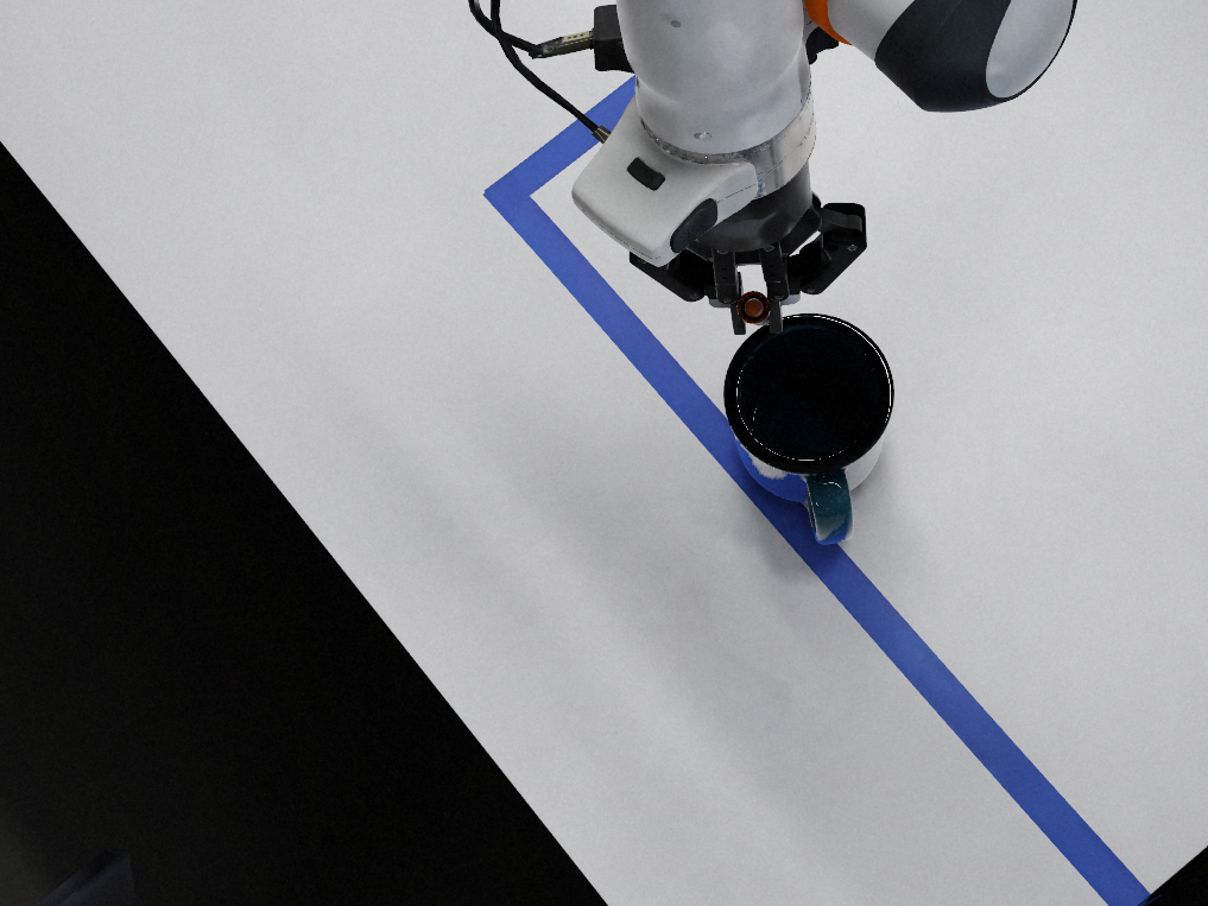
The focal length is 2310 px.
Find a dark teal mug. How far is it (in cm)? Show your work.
Position in the image: (797, 422)
Endpoints: (775, 495), (835, 317)
Size in the image = sqrt((835 - 775)**2 + (495 - 317)**2) = 188 px
Physical size ~ 12.5 cm
Distance = focal length * physical size / size in the image = 2310 * 12.5 / 188 = 153.6 cm
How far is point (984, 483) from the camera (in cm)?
149.3
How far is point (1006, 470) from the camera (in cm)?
149.3
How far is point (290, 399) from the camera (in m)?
1.584
